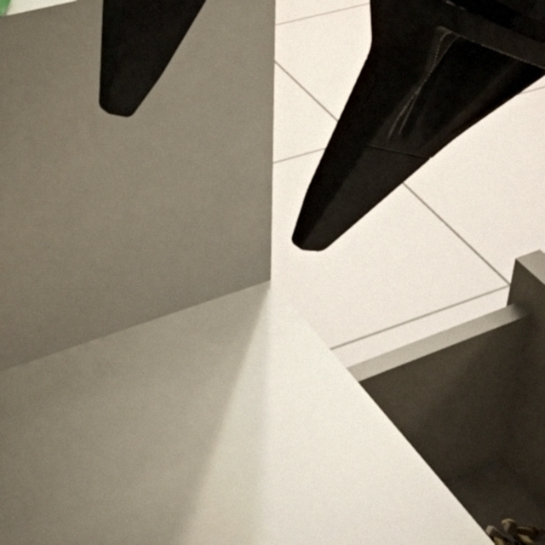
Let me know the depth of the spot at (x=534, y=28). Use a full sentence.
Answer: From the lens, the spot at (x=534, y=28) is about 244 mm away.
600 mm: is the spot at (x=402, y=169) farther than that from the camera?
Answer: nope
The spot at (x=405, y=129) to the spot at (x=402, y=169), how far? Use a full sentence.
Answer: Between the spot at (x=405, y=129) and the spot at (x=402, y=169), the distance is 13 mm.
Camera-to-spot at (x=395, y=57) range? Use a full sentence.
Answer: The z-distance from the camera to the spot at (x=395, y=57) is 252 mm.
